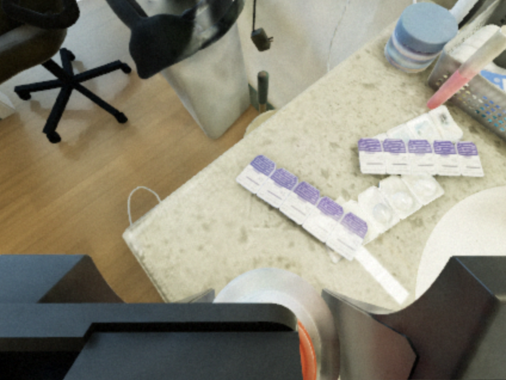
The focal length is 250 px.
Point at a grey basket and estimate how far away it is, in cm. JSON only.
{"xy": [477, 84], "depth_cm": 28.2}
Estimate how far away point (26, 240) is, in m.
1.11
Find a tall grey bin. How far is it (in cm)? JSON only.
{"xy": [158, 2], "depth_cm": 92.7}
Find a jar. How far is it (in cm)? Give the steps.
Location: (408, 55)
Endpoints: (386, 43), (430, 64)
Size in the image = sqrt((430 - 386)**2 + (64 - 43)**2) = 49 px
Physical size ~ 6.4 cm
Distance = focal length * physical size / size in the image = 250 * 6.4 / 49 = 32.7 cm
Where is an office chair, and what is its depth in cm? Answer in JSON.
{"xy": [1, 40], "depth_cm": 86.8}
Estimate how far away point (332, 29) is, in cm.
61.8
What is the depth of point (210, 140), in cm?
129.7
